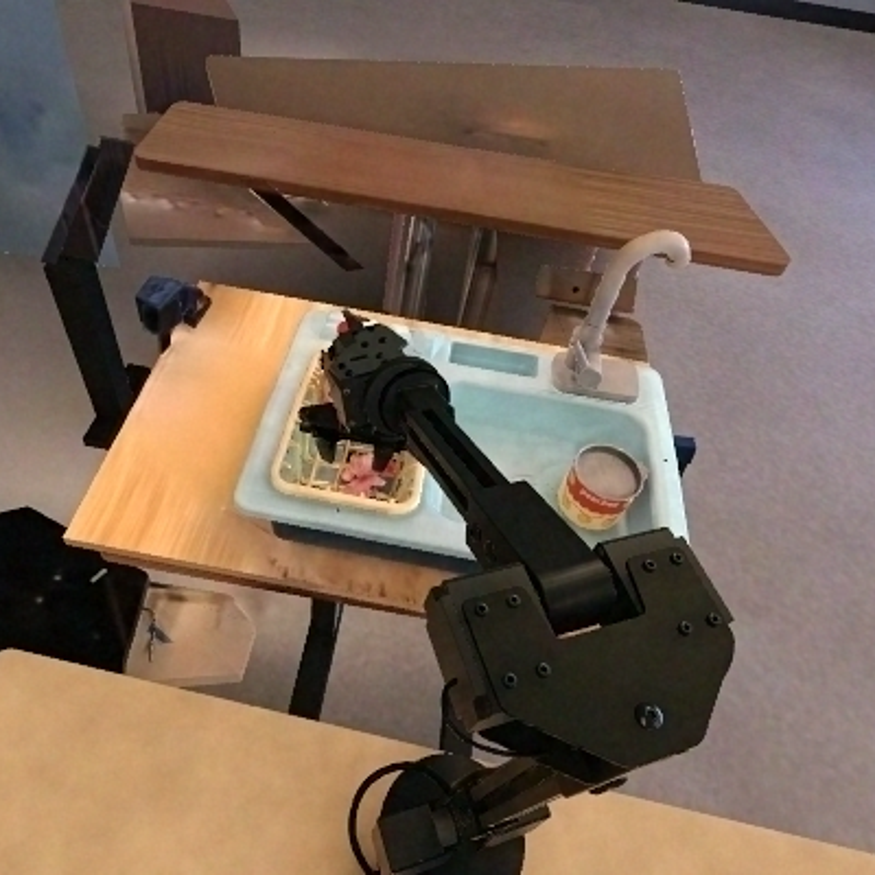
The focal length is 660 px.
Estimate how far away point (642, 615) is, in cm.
22.8
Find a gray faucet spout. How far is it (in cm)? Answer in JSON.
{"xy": [607, 298], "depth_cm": 61.1}
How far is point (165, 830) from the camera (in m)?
0.496
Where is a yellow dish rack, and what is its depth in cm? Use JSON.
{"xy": [403, 506], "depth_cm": 55.7}
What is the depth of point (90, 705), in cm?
54.7
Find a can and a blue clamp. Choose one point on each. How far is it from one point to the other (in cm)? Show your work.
Can: pixel (582, 499), depth ~ 61.3 cm
Blue clamp: pixel (167, 294), depth ~ 73.0 cm
Gap across the image ~ 47.7 cm
Depth gap = 73.0 - 61.3 = 11.7 cm
Distance = sqrt(gap across the image**2 + depth gap**2) = sqrt(47.7**2 + 11.7**2) = 49.1 cm
